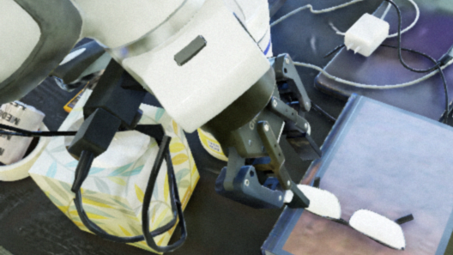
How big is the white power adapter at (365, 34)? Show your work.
True size ≈ 5.8 cm
Opposite edges: (352, 49), (380, 19)
Apparent size = √((380 - 352)² + (49 - 19)²) = 41 px
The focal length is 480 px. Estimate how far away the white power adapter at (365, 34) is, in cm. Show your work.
Depth = focal length · true size / apparent size = 480 · 5.8 / 41 = 67.9 cm
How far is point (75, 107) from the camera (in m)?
0.524
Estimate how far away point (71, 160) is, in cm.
48.5
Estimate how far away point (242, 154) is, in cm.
36.7
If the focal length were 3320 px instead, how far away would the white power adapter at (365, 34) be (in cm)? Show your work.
Depth = focal length · true size / apparent size = 3320 · 5.8 / 41 = 469.7 cm
